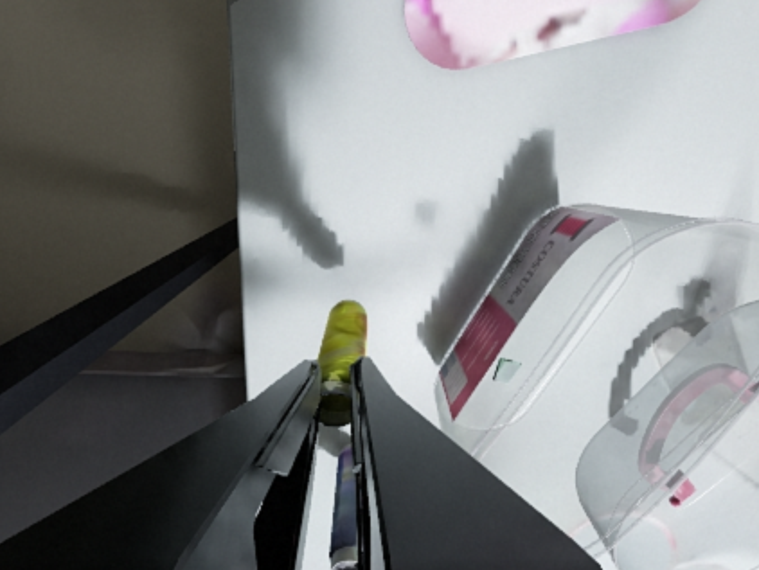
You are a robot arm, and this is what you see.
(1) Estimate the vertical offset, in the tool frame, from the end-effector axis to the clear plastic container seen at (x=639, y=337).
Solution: 1.3 centimetres down
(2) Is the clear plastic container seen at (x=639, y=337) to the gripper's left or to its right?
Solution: Right
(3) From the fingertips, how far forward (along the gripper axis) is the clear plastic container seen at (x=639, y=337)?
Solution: About 4.8 centimetres
